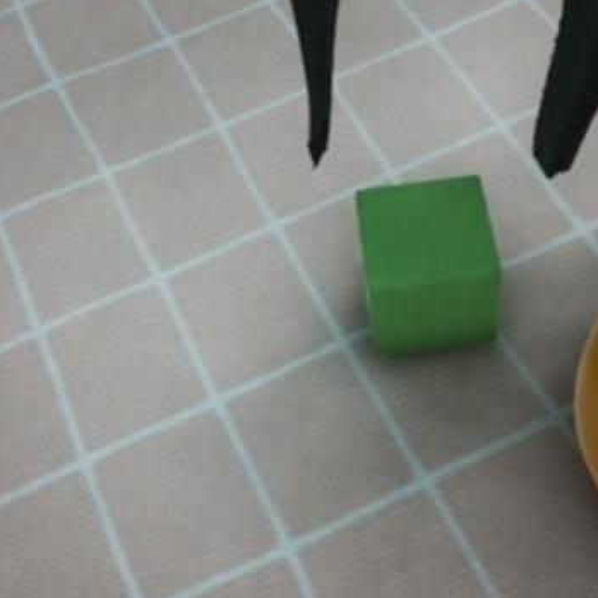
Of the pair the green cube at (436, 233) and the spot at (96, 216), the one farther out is the spot at (96, 216).
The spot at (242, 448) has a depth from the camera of 28.8 centimeters.
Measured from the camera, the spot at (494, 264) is 27.1 centimeters away.
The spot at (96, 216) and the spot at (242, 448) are 9.5 centimeters apart.
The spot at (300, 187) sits 33.4 centimeters from the camera.
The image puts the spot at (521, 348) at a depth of 29.5 centimeters.
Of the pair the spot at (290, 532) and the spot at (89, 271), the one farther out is the spot at (89, 271).
